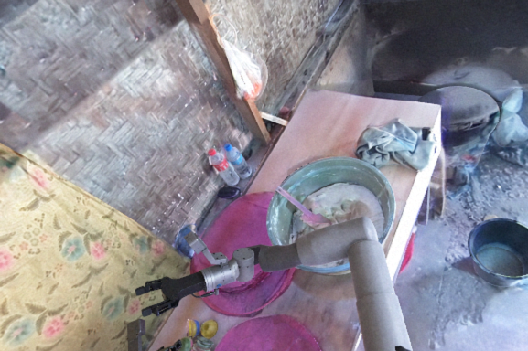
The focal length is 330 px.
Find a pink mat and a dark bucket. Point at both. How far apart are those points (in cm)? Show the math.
Pink mat: pixel (240, 302), depth ≈ 114.4 cm
Dark bucket: pixel (521, 252), depth ≈ 175.7 cm
Gap across the image ≈ 141.1 cm
Depth gap = 175.7 - 114.4 = 61.3 cm
Total distance = sqrt(gap across the image^2 + depth gap^2) = sqrt(141.1^2 + 61.3^2) = 153.8 cm
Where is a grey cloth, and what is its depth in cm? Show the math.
Pixel: (376, 149)
Edge pixels: (357, 138), (435, 151)
Size in the image = sqrt((435 - 357)^2 + (151 - 138)^2) = 79 px
Real size ≈ 29.7 cm
Distance = focal length * real size / size in the image = 330 * 29.7 / 79 = 124.1 cm
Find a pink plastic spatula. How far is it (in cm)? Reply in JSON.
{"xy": [315, 225], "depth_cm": 117.2}
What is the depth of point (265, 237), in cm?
124.7
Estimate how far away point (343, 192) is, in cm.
119.2
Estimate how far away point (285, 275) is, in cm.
115.3
